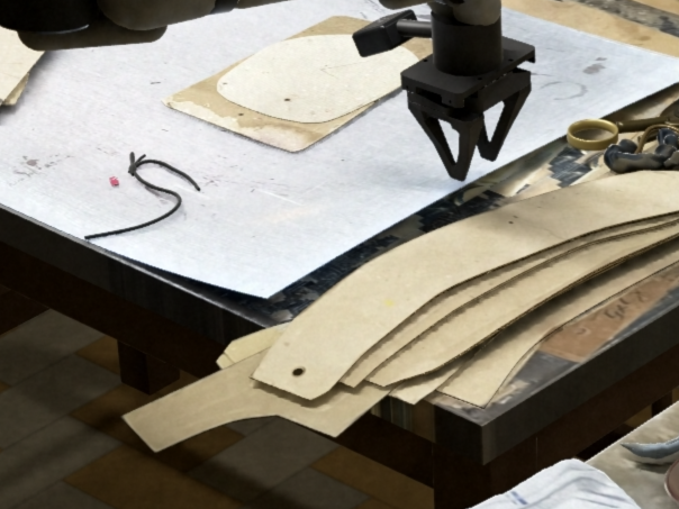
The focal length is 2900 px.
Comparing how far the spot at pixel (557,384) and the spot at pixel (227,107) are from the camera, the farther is the spot at pixel (227,107).
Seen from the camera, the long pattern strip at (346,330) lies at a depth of two hundred twenty-five centimetres.
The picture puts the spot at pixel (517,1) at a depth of two hundred eighty-three centimetres.
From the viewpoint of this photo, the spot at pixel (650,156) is two hundred forty-five centimetres away.
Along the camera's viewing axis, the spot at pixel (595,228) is two hundred thirty-six centimetres out.
